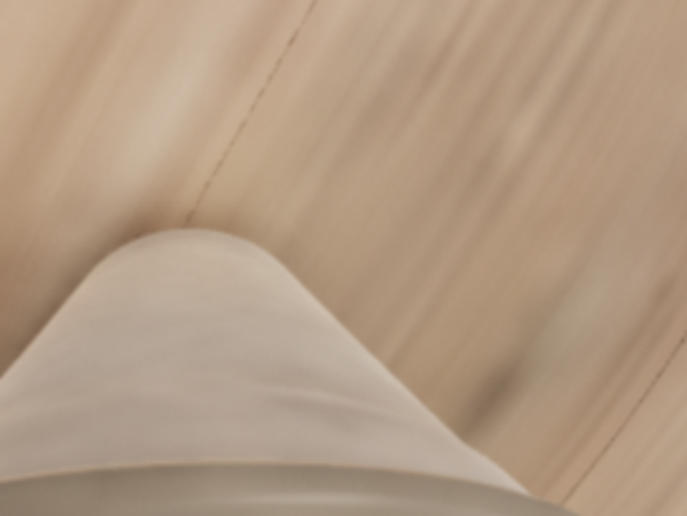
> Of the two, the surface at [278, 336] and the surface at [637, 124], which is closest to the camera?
the surface at [278, 336]
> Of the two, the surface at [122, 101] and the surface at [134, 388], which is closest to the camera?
the surface at [134, 388]
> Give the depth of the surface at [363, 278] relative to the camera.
18 cm
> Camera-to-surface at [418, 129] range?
17 cm
